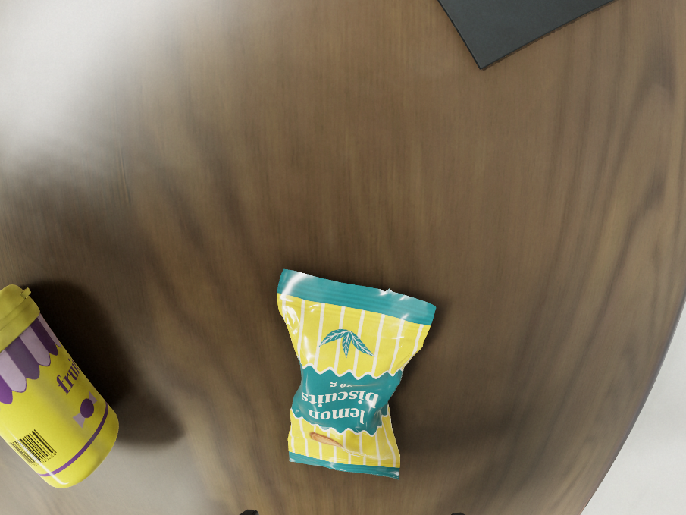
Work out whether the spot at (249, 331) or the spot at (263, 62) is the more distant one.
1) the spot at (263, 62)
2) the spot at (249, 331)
2

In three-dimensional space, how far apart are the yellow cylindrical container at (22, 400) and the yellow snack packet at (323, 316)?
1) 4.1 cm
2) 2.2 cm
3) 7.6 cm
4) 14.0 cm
4

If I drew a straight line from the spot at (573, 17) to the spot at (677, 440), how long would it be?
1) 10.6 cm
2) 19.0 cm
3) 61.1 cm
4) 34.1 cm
4

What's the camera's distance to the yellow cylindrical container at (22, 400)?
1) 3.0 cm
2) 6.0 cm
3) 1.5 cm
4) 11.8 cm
4

